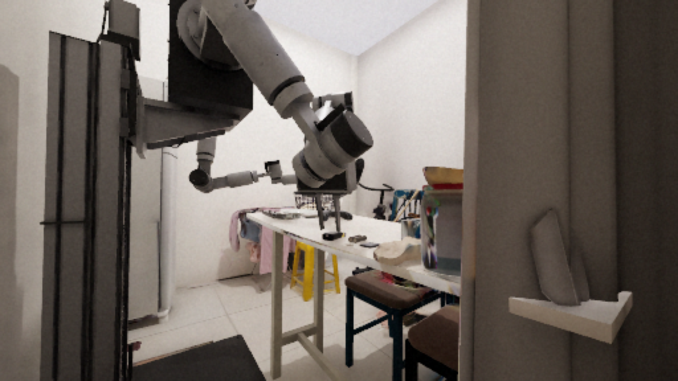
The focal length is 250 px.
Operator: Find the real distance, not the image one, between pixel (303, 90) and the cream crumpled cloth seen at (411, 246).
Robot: Around 12.3 in
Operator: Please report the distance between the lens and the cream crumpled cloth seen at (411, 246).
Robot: Around 17.2 in
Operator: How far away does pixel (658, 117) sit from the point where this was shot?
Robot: Around 11.3 in
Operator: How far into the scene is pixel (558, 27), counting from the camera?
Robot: Around 10.7 in
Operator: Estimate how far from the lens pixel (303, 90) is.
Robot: Around 13.5 in
